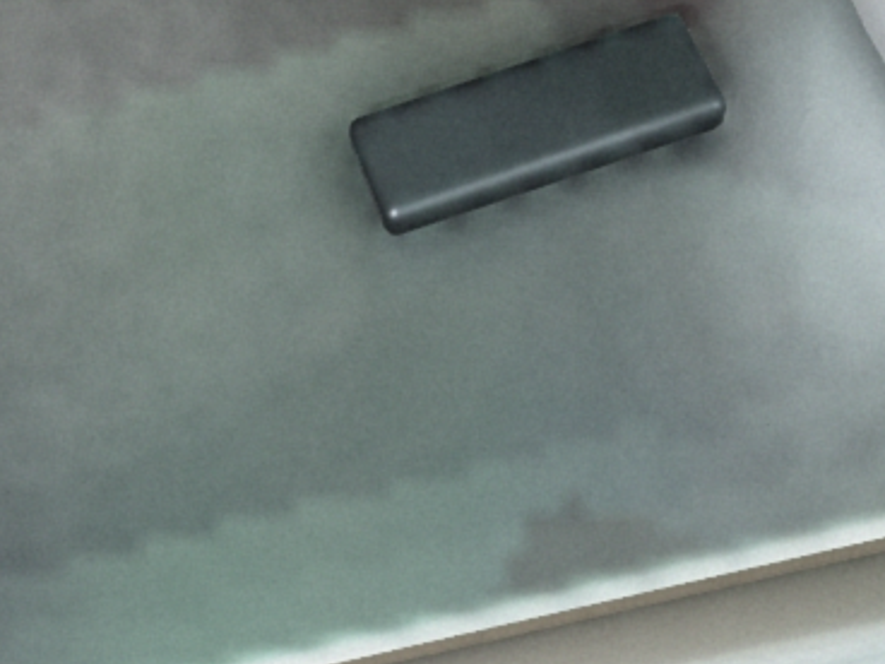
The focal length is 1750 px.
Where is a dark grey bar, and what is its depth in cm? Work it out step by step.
Position in the image: (405, 152)
Endpoints: (365, 180), (706, 67)
Span in the image = √((706 - 365)² + (180 - 67)²) = 359 px
True span ≈ 4.2 cm
Distance from the camera = focal length · true span / span in the image = 1750 · 4.2 / 359 = 20.5 cm
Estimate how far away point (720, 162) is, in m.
0.207
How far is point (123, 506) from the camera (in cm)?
19.5
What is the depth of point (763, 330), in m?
0.197
